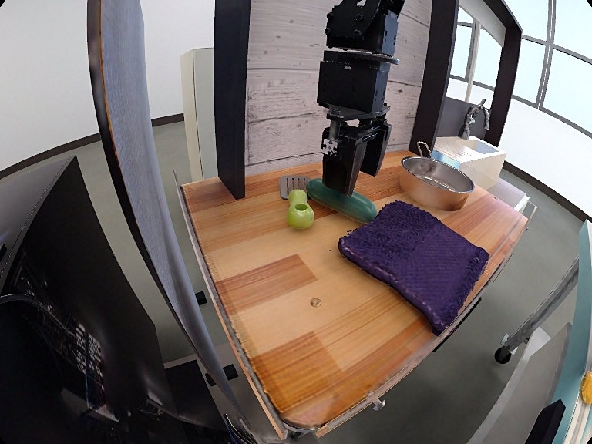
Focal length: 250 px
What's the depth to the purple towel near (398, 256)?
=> The purple towel near (398, 256) appears at a camera distance of 16.6 centimeters.
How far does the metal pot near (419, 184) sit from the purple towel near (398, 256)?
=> Going straight from the purple towel near (398, 256) to the metal pot near (419, 184) covers 12.2 centimeters.
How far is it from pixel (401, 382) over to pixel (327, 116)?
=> The direct distance between pixel (401, 382) and pixel (327, 116) works out to 68.6 centimeters.
